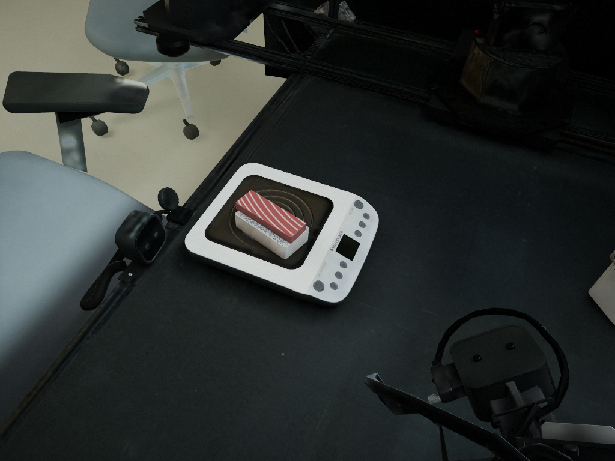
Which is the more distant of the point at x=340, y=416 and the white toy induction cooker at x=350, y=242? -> the white toy induction cooker at x=350, y=242
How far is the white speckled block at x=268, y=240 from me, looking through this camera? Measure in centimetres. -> ~51.2cm
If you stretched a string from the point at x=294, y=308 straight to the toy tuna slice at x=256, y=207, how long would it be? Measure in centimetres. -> ~11.1cm
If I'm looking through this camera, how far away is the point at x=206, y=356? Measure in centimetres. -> ~47.6cm
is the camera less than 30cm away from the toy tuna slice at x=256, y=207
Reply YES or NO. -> NO
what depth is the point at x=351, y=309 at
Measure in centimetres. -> ~51.9cm
